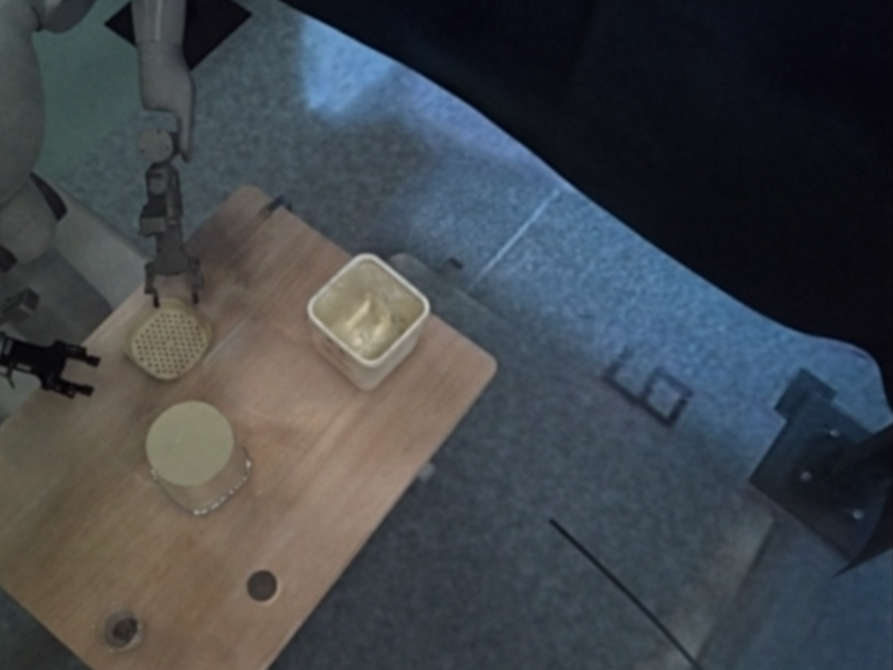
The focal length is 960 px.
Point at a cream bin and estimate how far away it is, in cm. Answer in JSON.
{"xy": [183, 467], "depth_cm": 145.6}
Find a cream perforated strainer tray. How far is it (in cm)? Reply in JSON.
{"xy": [183, 338], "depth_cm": 168.1}
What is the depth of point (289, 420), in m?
1.630
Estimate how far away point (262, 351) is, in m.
1.681
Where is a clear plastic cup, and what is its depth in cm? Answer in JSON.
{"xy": [105, 642], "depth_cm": 141.9}
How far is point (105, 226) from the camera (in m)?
2.152
